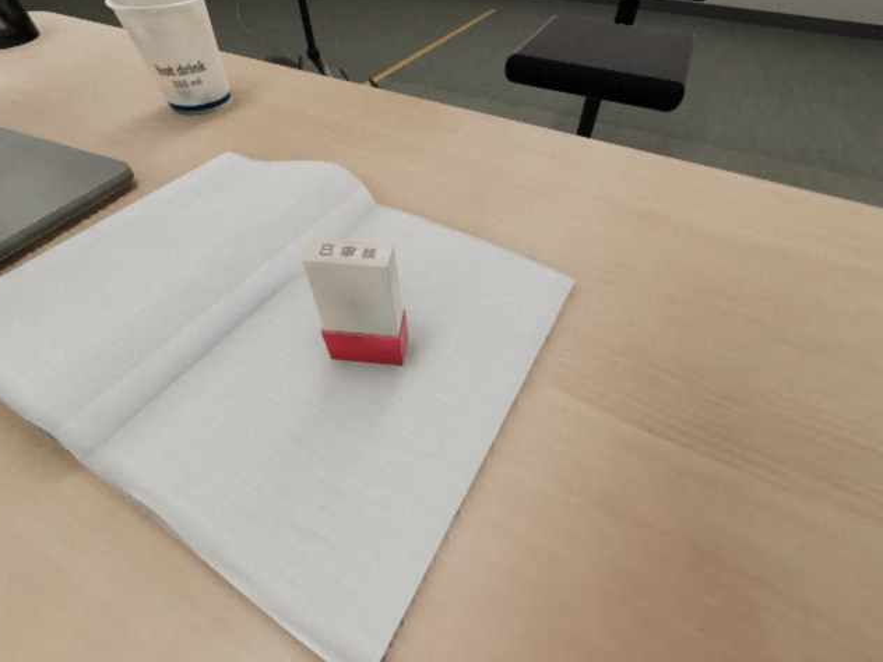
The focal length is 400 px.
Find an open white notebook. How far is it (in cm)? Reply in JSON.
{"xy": [362, 478], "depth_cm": 16.7}
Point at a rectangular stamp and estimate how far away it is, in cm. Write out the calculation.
Pixel: (345, 281)
Edges: (317, 309), (400, 293)
Size in the image = sqrt((400 - 317)^2 + (309 - 293)^2) = 85 px
True size ≈ 3.7 cm
Distance from the camera = focal length * true size / size in the image = 400 * 3.7 / 85 = 17.4 cm
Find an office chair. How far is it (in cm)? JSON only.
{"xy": [643, 81], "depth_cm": 100.2}
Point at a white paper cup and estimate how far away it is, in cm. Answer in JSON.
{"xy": [171, 55], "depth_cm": 33.8}
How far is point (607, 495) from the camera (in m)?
0.167
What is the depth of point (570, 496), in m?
0.167
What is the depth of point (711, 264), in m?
0.257
